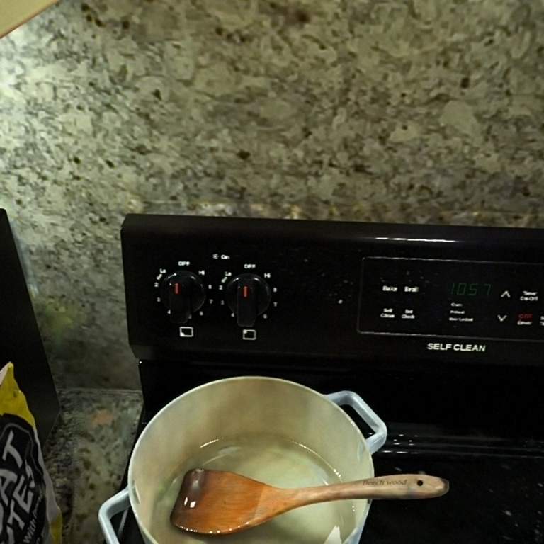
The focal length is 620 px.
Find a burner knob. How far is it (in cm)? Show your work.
Position in the image: (189, 288)
Edge pixels: (174, 272), (191, 312)
Span in pixels = √((191 − 174)² + (312 − 272)²) = 43 px
Actual span ≈ 4.9 cm
Distance = focal length × actual span / span in pixels = 620 × 4.9 / 43 = 70.7 cm
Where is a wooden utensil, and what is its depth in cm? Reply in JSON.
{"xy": [257, 496], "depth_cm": 67.0}
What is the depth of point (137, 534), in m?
0.69
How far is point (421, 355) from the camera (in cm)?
70.6
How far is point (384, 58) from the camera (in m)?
0.64
